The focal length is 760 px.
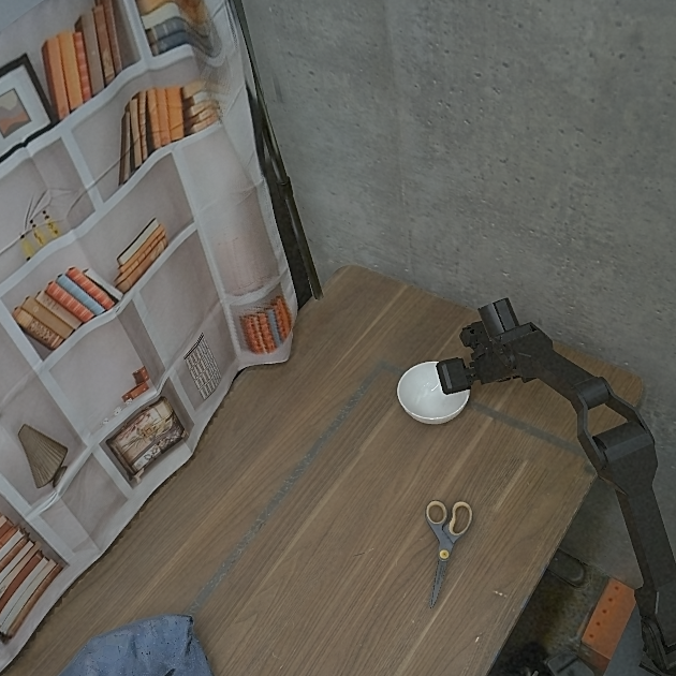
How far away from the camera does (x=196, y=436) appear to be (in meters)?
1.489

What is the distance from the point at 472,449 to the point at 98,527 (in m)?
0.699

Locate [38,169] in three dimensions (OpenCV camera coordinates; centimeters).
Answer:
(-39.9, -22.5, 100.4)

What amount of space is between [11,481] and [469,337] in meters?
0.792

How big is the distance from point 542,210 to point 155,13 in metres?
0.731

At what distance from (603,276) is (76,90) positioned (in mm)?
936

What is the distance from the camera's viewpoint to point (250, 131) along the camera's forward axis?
1.320 metres

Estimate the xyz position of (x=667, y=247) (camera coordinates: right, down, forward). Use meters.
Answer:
(0.546, -0.150, 1.248)

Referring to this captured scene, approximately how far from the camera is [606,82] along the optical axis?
3.671 ft

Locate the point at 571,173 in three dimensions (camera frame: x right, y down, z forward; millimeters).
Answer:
(392, -277, 1268)

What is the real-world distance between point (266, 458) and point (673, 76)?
3.158 feet

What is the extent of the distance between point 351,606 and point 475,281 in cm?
71.6

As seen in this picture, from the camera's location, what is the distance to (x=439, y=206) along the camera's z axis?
1.520 meters

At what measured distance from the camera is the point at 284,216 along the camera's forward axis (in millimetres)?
1645

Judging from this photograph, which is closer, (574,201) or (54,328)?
(54,328)

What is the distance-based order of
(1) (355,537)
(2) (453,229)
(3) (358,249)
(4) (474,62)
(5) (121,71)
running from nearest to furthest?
(5) (121,71)
(4) (474,62)
(1) (355,537)
(2) (453,229)
(3) (358,249)

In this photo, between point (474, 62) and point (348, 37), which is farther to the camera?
point (348, 37)

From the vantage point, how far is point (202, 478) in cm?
148.3

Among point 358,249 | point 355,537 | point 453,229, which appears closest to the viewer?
point 355,537

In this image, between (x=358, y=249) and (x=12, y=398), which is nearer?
(x=12, y=398)

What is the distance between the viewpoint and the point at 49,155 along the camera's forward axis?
1007mm

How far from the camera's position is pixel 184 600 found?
1321 millimetres

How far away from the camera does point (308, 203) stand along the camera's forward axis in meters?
1.791
